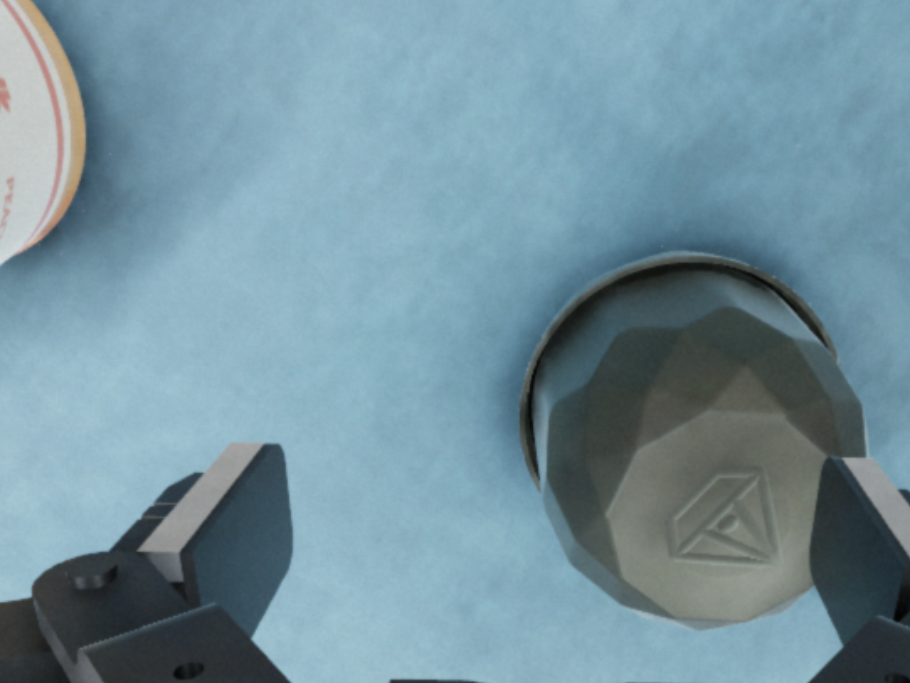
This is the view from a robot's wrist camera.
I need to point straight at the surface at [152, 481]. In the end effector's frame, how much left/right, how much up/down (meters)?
It's 0.110m left and 0.039m down.
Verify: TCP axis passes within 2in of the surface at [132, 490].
nope
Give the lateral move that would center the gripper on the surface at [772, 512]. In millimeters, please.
My estimate is 42mm right.
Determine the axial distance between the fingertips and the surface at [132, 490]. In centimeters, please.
The surface at [132, 490] is 8.7cm ahead.
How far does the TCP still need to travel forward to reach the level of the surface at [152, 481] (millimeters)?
About 87mm along the axis.
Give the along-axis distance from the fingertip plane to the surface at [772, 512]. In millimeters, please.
20mm.
